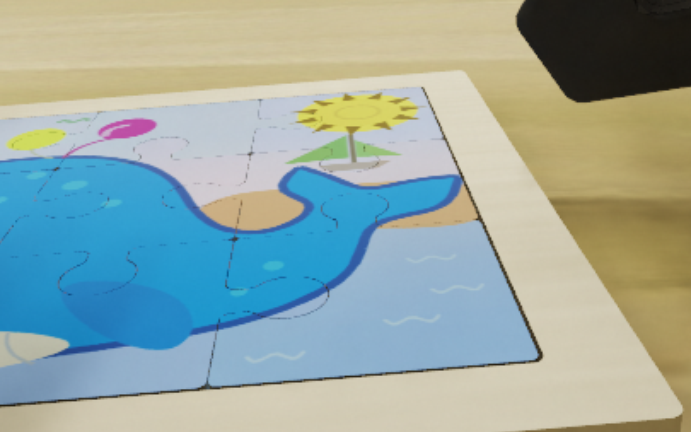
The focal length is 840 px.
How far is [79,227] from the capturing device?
11.0 centimetres

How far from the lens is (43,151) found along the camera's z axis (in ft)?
0.457

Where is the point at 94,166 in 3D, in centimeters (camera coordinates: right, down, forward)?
(-3.9, -0.8, 13.1)

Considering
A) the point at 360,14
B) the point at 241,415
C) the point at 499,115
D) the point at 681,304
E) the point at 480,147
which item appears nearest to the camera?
the point at 241,415

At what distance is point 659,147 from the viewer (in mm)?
136

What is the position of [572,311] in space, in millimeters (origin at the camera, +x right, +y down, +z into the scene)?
(23, 9, 83)

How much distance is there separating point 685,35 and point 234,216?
60 millimetres

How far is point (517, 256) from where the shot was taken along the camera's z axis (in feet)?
0.310

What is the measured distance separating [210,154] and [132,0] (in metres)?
0.192

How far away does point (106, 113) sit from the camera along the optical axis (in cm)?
15.7

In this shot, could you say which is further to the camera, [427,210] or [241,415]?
[427,210]

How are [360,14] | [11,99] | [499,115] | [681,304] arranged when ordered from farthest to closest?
[360,14], [11,99], [499,115], [681,304]

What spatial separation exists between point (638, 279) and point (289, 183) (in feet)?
0.160

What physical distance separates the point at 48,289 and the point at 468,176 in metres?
0.057

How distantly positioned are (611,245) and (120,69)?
0.143m

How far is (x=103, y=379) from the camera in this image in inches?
3.09

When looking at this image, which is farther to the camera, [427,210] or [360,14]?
[360,14]

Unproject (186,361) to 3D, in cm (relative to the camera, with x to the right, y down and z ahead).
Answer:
(-1.5, 1.4, 8.0)

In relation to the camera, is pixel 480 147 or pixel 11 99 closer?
pixel 480 147

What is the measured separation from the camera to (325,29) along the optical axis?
23.6 centimetres

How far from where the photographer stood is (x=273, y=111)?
150mm

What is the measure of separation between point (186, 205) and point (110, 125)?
0.043 meters

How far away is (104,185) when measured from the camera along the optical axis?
0.123 m
